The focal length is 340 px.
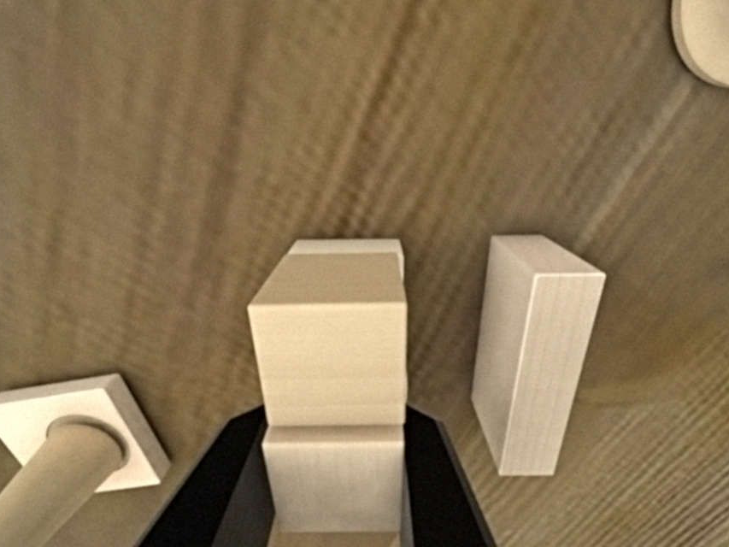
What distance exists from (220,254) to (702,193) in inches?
5.39

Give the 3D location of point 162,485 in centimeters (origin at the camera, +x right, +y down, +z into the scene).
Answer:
(-8.1, 8.5, 14.2)

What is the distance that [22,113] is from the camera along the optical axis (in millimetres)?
90

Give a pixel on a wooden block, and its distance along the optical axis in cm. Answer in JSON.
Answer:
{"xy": [307, 461], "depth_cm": 7.0}

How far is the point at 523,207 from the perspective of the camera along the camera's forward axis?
95mm

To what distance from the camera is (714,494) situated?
0.137 meters

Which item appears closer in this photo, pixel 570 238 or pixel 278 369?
pixel 278 369

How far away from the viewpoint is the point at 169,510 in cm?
5.8

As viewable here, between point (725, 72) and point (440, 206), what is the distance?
0.227ft

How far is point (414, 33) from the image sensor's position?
8.1cm

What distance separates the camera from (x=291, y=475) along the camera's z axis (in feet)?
0.234

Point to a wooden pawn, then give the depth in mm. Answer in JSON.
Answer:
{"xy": [20, 522], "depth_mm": 92}

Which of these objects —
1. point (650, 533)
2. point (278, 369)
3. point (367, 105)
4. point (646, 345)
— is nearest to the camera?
point (278, 369)

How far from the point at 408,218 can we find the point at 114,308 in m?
0.096

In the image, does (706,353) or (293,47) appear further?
(706,353)

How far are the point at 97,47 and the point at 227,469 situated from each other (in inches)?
3.94

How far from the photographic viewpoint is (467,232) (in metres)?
0.098

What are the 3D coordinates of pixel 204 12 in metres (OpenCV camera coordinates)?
(-0.037, -0.060, 0.081)

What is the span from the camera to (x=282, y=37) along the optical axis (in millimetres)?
82
